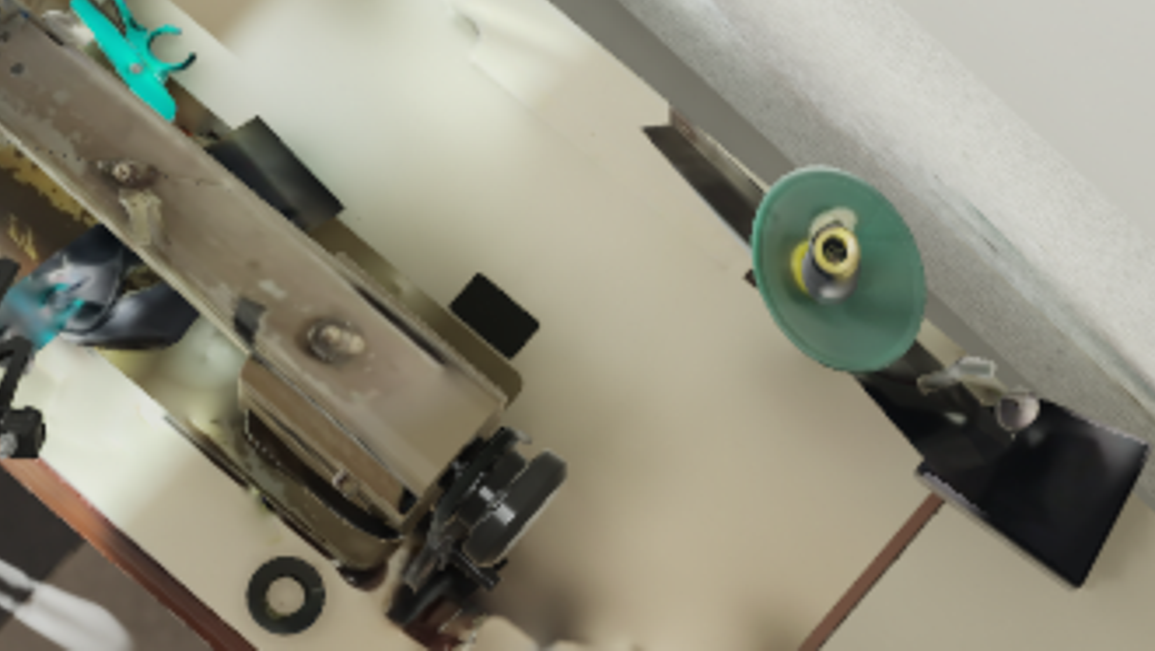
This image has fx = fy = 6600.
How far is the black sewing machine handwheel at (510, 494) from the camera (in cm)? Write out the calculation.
True size ≈ 8.9 cm
Edge pixels: (462, 551), (549, 450)
Size in pixels = √((549 − 462)² + (551 − 450)²) = 133 px
Depth = focal length × true size / size in pixels = 6600 × 8.9 / 133 = 441.7 cm
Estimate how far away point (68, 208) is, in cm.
459.6
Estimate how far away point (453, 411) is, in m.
4.337
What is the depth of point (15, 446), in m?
4.384
